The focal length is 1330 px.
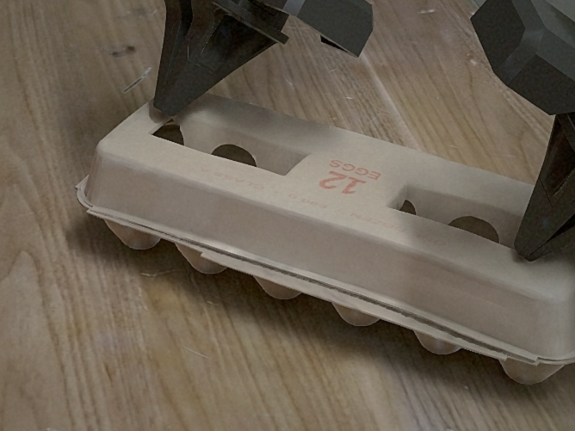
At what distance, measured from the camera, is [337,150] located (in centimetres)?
73.1

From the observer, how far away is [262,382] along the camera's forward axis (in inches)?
26.64

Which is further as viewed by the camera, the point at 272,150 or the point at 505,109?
the point at 505,109

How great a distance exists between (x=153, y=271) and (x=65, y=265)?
0.166ft

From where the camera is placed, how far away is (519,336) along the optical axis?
641 mm

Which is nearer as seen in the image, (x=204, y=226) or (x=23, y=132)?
(x=204, y=226)

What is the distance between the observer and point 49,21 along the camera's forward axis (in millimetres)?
1005

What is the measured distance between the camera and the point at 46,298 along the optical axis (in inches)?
28.75

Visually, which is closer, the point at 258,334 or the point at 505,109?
the point at 258,334

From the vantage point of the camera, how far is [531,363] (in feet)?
2.095

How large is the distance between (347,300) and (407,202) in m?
0.101

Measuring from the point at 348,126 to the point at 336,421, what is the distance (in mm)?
282

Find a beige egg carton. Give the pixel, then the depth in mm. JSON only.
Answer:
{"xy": [473, 286], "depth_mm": 645}

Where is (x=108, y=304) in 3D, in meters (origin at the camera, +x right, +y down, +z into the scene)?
(-0.098, 0.049, 0.727)

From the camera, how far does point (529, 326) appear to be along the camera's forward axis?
637 mm

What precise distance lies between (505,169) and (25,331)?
0.322 metres

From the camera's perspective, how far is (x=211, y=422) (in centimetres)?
65.2

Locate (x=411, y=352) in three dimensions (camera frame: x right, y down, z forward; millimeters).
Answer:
(65, 72, 697)
